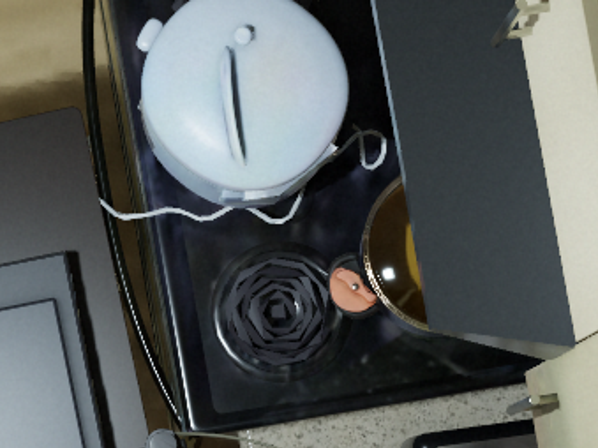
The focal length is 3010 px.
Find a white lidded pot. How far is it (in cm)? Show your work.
Pixel: (216, 129)
Edges: (139, 104), (347, 104)
Size in the image = 347 - 139 = 208 px
Real size ≈ 26.4 cm
Depth = focal length * real size / size in the image = 3010 * 26.4 / 208 = 382.0 cm
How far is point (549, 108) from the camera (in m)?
3.04
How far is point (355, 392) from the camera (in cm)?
405.5
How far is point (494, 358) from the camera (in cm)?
406.0
